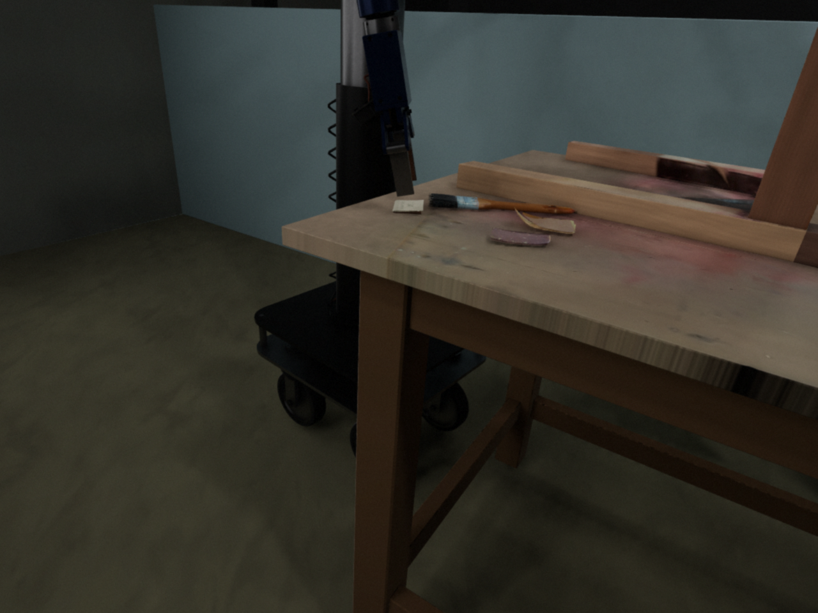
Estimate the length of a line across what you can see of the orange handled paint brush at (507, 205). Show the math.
Real size ≈ 21.0 cm
Edges: (427, 199), (575, 211)
Size in the image = √((575 − 427)² + (211 − 199)²) = 148 px
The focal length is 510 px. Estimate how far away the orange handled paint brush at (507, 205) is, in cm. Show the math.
Depth = focal length × real size / size in the image = 510 × 21.0 / 148 = 72.4 cm
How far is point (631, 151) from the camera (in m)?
1.046
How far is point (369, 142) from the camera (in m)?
1.153
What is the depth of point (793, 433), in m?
0.428
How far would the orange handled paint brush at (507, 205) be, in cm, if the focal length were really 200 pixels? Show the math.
Depth = focal length × real size / size in the image = 200 × 21.0 / 148 = 28.4 cm
